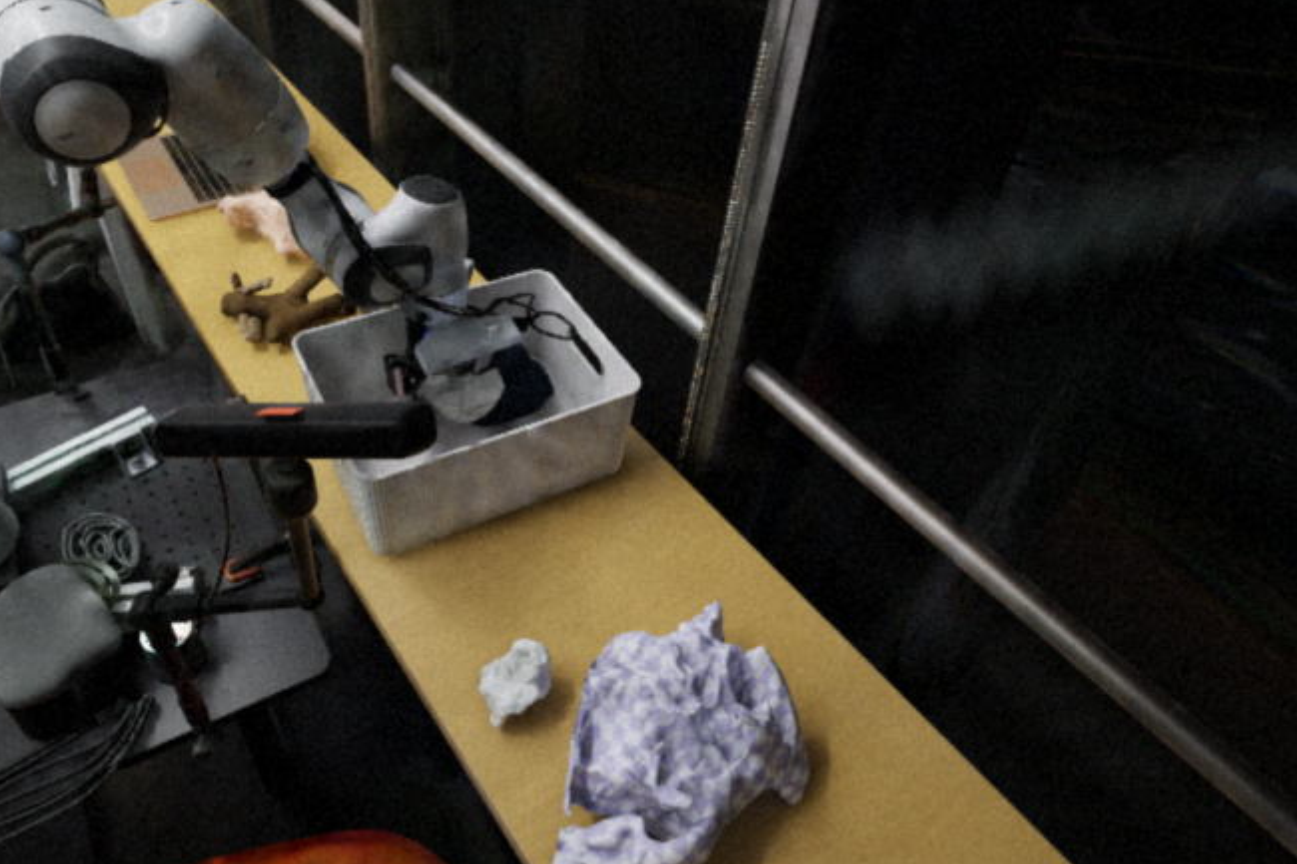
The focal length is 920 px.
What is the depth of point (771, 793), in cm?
97.2
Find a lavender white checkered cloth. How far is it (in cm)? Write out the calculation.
Position in the image: (705, 705)
Edge pixels: (566, 784), (794, 705)
Size in the image = √((794 − 566)² + (784 − 705)²) = 241 px
True size ≈ 25.0 cm
Distance from the camera = focal length × true size ÷ size in the image = 920 × 25.0 ÷ 241 = 95.4 cm
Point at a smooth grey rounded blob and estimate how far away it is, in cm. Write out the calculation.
Position in the image: (26, 681)
Edge pixels: (6, 712), (91, 558)
Size in the image = √((91 − 6)² + (712 − 558)²) = 176 px
True size ≈ 18.7 cm
Distance from the camera = focal length × true size ÷ size in the image = 920 × 18.7 ÷ 176 = 97.8 cm
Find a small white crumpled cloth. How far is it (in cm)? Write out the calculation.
Position in the image: (513, 693)
Edge pixels: (485, 699), (550, 655)
Size in the image = √((550 − 485)² + (699 − 655)²) = 78 px
True size ≈ 8.4 cm
Distance from the camera = focal length × true size ÷ size in the image = 920 × 8.4 ÷ 78 = 99.1 cm
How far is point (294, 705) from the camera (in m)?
1.80
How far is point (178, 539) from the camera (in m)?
1.13
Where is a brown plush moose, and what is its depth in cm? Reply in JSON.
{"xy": [278, 308], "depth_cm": 143.7}
